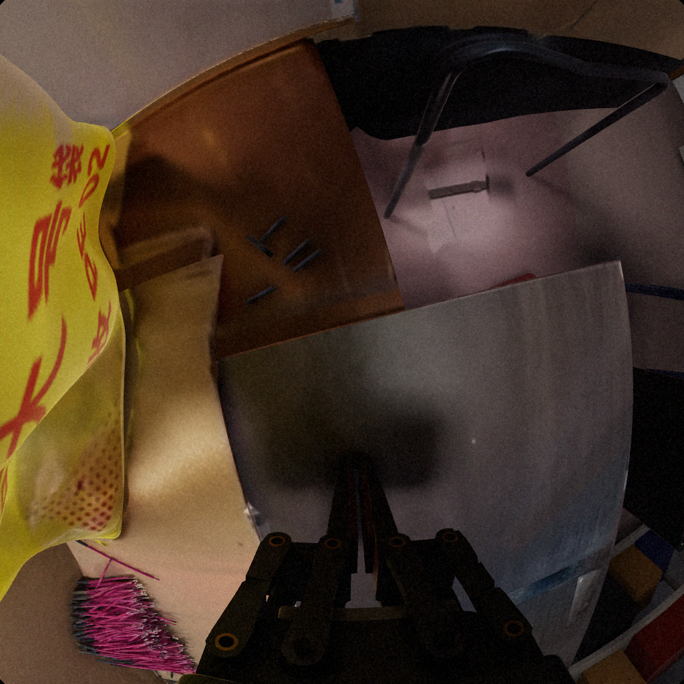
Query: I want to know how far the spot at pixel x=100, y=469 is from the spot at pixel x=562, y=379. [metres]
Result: 0.289m
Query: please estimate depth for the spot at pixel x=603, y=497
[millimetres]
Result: 188mm
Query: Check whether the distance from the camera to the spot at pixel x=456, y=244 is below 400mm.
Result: no
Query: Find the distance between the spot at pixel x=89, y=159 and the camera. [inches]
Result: 2.6in
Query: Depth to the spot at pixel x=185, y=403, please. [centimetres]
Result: 17.4cm
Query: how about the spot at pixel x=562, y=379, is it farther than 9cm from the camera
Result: yes
